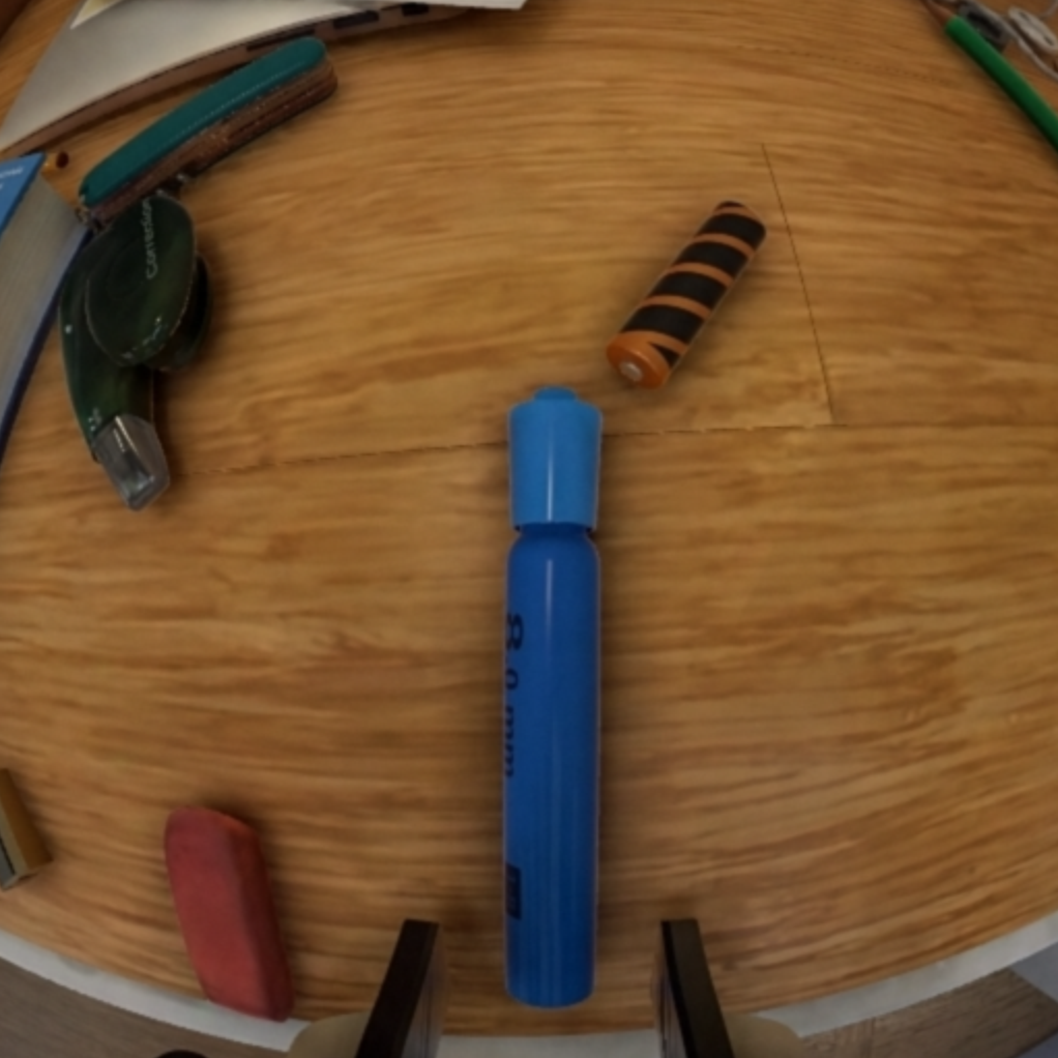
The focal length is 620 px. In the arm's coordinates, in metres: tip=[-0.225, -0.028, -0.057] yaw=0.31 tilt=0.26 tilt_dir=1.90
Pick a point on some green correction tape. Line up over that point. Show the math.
Green correction tape: pixel (129, 278)
Spot straight below the gripper: (553, 926)
Offset right in the picture: about -0.104 m
Offset up in the picture: about 0.144 m
Picture right, in the arm's axes = (cos(yaw), sin(yaw)) = (cos(0.31), sin(0.31)) = (0.952, 0.305)
Picture up, in the arm's axes = (-sin(yaw), cos(yaw)) = (-0.305, 0.952)
Move = offset right * picture right + offset up * picture up = -0.104 * (0.952, 0.305) + 0.144 * (-0.305, 0.952) = (-0.143, 0.105) m
Target = tip + move = (-0.225, -0.028) + (-0.143, 0.105) = (-0.368, 0.077) m
Distance to move = sqrt((-0.143)^2 + 0.105^2) = 0.177 m
Lined up before the move (within 0.02 m)? 0.177 >= 0.02, so no
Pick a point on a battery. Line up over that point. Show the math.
Battery: pixel (688, 297)
Spot straight below the gripper: (553, 926)
Offset right in the picture: about 0.028 m
Offset up in the picture: about 0.131 m
Picture right, in the arm's axes = (cos(yaw), sin(yaw)) = (cos(0.31), sin(0.31)) = (0.952, 0.305)
Picture up, in the arm's axes = (-sin(yaw), cos(yaw)) = (-0.305, 0.952)
Move = offset right * picture right + offset up * picture up = 0.028 * (0.952, 0.305) + 0.131 * (-0.305, 0.952) = (-0.013, 0.133) m
Target = tip + move = (-0.225, -0.028) + (-0.013, 0.133) = (-0.238, 0.105) m
Distance to move = sqrt((-0.013)^2 + 0.133^2) = 0.134 m
Lined up before the move (within 0.02 m)? 0.134 >= 0.02, so no
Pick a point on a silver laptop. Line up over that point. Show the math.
Silver laptop: pixel (59, 98)
Spot straight below the gripper: (553, 926)
Offset right in the picture: about -0.196 m
Offset up in the picture: about 0.253 m
Picture right, in the arm's axes = (cos(yaw), sin(yaw)) = (cos(0.31), sin(0.31)) = (0.952, 0.305)
Picture up, in the arm's axes = (-sin(yaw), cos(yaw)) = (-0.305, 0.952)
Move = offset right * picture right + offset up * picture up = -0.196 * (0.952, 0.305) + 0.253 * (-0.305, 0.952) = (-0.264, 0.181) m
Target = tip + move = (-0.225, -0.028) + (-0.264, 0.181) = (-0.489, 0.153) m
Distance to move = sqrt((-0.264)^2 + 0.181^2) = 0.320 m
Lined up before the move (within 0.02 m)? 0.320 >= 0.02, so no
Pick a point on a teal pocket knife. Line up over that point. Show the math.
Teal pocket knife: pixel (226, 104)
Spot straight below the gripper: (553, 926)
Offset right in the picture: about -0.094 m
Offset up in the picture: about 0.204 m
Picture right, in the arm's axes = (cos(yaw), sin(yaw)) = (cos(0.31), sin(0.31)) = (0.952, 0.305)
Picture up, in the arm's axes = (-sin(yaw), cos(yaw)) = (-0.305, 0.952)
Move = offset right * picture right + offset up * picture up = -0.094 * (0.952, 0.305) + 0.204 * (-0.305, 0.952) = (-0.152, 0.166) m
Target = tip + move = (-0.225, -0.028) + (-0.152, 0.166) = (-0.377, 0.138) m
Distance to move = sqrt((-0.152)^2 + 0.166^2) = 0.225 m
Lined up before the move (within 0.02 m)? 0.225 >= 0.02, so no
